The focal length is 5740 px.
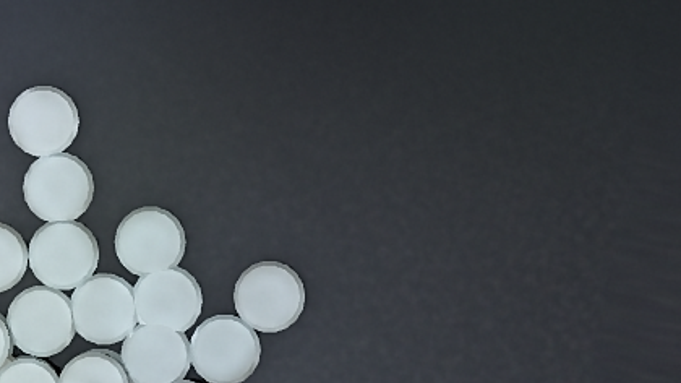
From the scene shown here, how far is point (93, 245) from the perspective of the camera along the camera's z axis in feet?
4.206

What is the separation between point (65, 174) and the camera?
1.283 m

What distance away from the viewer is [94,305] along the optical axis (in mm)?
1282

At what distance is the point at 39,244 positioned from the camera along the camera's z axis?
128.3 cm

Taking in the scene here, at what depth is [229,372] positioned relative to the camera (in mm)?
1278

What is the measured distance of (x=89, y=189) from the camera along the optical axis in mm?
1282

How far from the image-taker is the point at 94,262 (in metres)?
1.282
